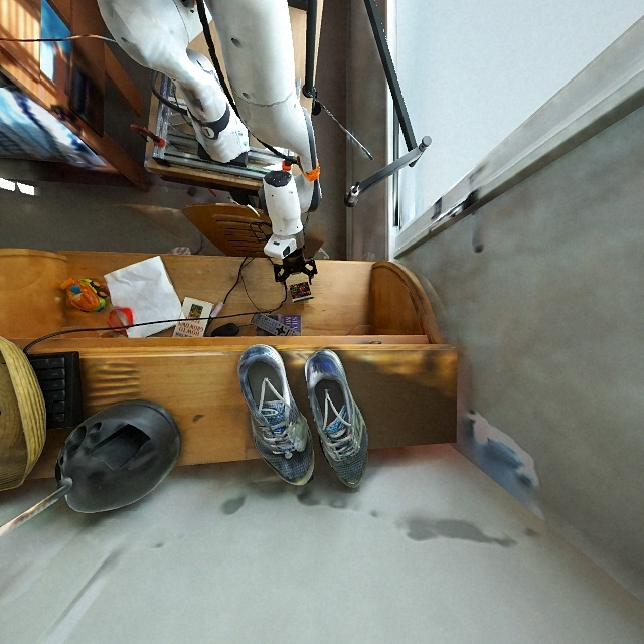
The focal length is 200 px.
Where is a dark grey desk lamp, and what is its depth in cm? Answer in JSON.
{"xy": [119, 443], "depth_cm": 33.2}
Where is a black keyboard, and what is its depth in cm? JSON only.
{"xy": [61, 370], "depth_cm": 34.4}
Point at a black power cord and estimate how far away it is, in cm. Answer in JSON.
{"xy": [219, 305], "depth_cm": 77.0}
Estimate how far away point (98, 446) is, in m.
0.310
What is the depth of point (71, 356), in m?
0.350
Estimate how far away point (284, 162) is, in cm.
76.0
